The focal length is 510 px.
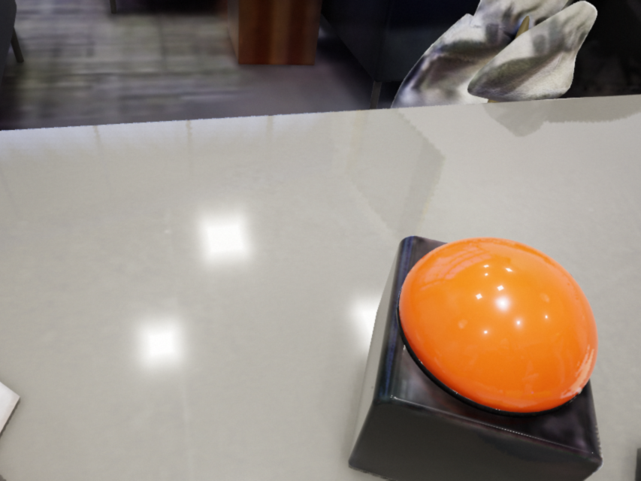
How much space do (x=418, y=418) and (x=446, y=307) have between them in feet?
0.161

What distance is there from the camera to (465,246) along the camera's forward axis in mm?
236

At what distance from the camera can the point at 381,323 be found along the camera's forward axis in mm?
277

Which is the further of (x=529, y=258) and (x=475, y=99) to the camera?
(x=475, y=99)

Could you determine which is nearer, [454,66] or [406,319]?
[406,319]

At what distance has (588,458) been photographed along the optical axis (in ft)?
0.682

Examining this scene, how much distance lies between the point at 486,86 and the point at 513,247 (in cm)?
42.2

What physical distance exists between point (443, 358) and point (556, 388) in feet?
0.148

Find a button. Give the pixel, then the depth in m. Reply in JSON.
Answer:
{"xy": [479, 377], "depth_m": 0.209}

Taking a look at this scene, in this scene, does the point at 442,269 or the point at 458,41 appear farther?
the point at 458,41

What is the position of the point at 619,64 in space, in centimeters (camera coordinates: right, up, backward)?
(38.6, 22.8, -67.6)

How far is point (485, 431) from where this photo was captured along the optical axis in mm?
213

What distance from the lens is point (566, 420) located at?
216mm

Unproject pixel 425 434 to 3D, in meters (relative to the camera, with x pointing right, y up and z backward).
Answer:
(0.046, -0.086, -0.227)

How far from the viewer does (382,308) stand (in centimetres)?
29.2

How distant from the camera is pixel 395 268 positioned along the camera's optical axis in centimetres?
27.8

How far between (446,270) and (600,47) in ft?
1.972

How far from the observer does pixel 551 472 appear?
22.2 centimetres
